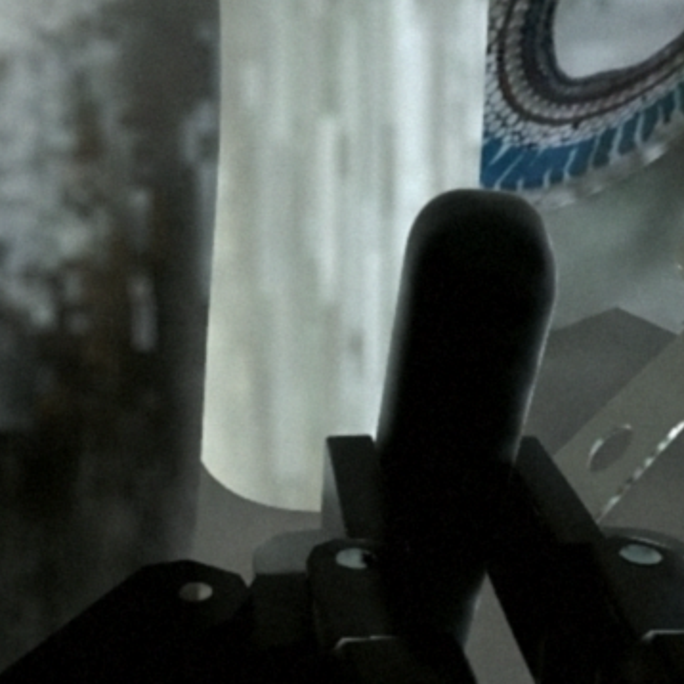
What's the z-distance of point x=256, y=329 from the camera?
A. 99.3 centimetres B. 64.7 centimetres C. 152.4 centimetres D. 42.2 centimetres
D
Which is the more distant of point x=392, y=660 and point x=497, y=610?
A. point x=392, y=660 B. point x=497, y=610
B
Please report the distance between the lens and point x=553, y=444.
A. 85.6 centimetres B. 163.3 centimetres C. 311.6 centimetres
A
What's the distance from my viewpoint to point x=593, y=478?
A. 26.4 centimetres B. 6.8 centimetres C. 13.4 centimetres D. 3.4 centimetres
A
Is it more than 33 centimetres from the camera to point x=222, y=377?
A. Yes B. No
A
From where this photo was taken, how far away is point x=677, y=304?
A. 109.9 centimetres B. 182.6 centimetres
A
